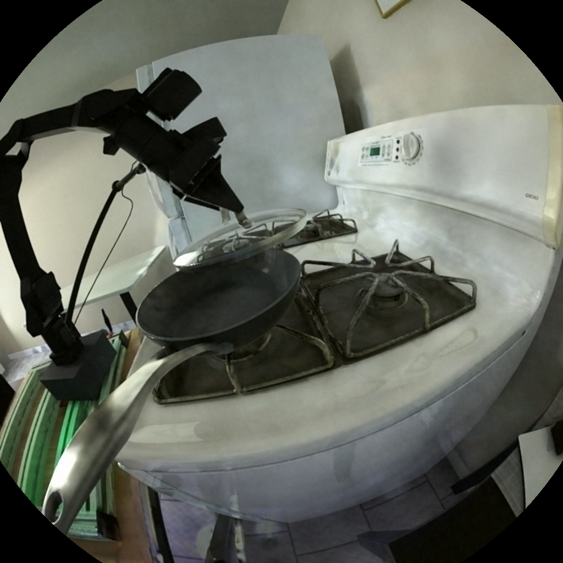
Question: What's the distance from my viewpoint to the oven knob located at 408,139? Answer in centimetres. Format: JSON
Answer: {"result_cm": 32.8}

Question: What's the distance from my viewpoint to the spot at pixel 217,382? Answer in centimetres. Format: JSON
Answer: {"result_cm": 25.7}

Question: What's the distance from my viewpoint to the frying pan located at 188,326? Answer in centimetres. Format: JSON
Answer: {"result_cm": 27.2}

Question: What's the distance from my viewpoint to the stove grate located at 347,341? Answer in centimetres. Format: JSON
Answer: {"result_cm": 22.1}

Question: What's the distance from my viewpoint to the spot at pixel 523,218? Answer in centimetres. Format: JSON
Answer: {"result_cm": 15.8}

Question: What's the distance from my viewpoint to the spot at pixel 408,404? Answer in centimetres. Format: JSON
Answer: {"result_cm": 15.7}

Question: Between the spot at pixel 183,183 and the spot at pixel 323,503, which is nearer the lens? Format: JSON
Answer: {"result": "spot at pixel 183,183"}

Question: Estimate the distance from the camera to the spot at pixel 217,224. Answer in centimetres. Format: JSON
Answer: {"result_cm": 82.5}

